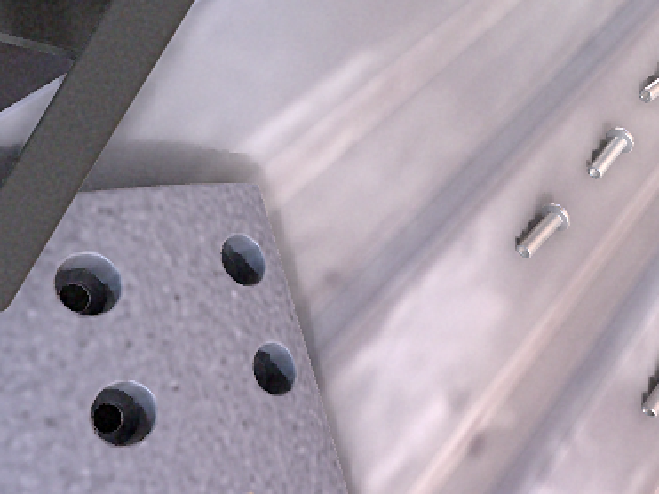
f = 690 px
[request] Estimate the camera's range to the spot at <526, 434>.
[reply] 24.7 cm
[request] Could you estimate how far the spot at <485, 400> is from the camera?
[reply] 23.5 cm
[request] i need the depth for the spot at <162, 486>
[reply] 15.6 cm
